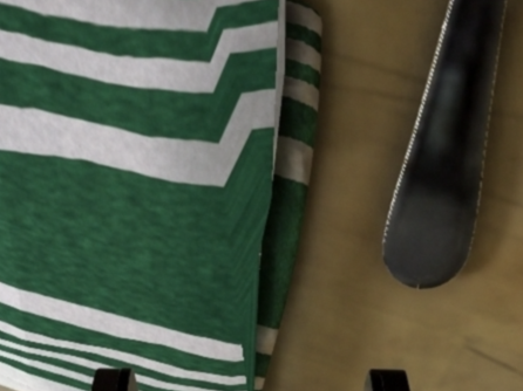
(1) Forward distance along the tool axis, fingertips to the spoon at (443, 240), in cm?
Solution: 4.4cm
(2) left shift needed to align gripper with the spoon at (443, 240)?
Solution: no
